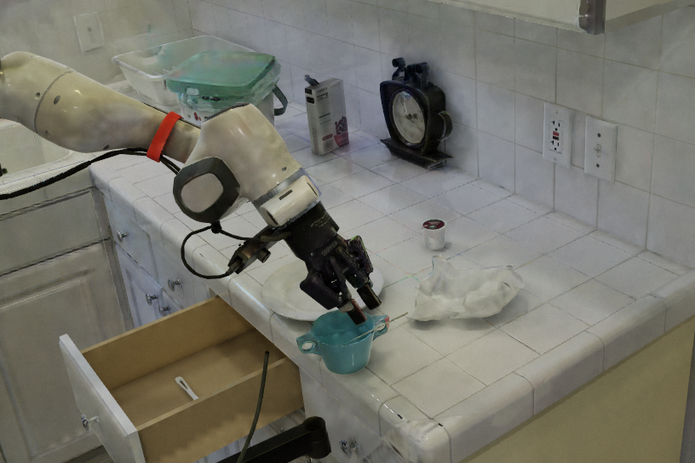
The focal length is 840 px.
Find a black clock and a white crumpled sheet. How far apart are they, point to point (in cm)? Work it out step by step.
Black clock: pixel (412, 111), depth ≈ 189.0 cm
White crumpled sheet: pixel (459, 300), depth ≈ 138.1 cm
Offset across the image ≈ 37.4 cm
Depth offset = 189.0 − 138.1 = 50.9 cm
Distance = √(offset across the image² + depth offset²) = √(37.4² + 50.9²) = 63.2 cm
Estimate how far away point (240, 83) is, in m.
1.898
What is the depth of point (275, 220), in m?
1.109
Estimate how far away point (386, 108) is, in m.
1.976
